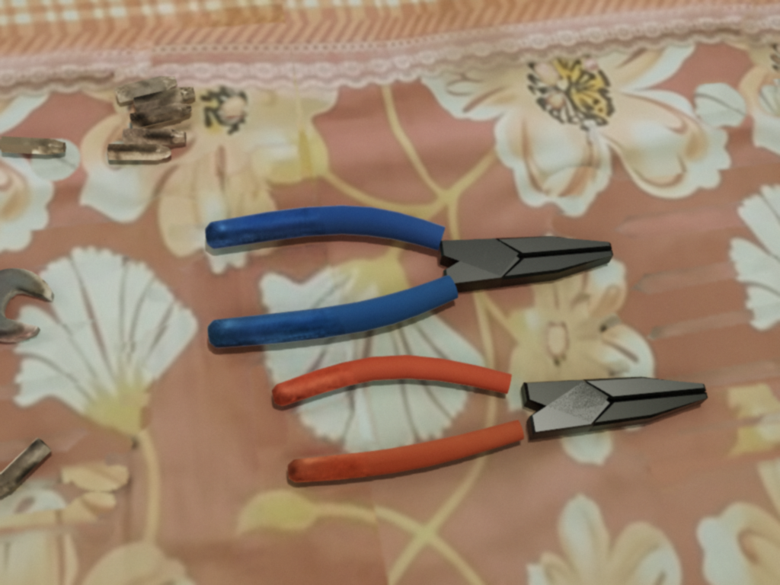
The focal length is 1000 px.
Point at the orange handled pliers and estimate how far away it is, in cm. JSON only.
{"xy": [580, 410], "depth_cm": 36.5}
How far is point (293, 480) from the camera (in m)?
0.352
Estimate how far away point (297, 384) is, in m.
0.363
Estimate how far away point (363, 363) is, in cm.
36.8
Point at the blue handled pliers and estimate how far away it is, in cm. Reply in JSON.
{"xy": [521, 260], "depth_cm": 38.8}
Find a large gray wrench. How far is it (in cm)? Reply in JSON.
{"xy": [15, 332], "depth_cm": 37.1}
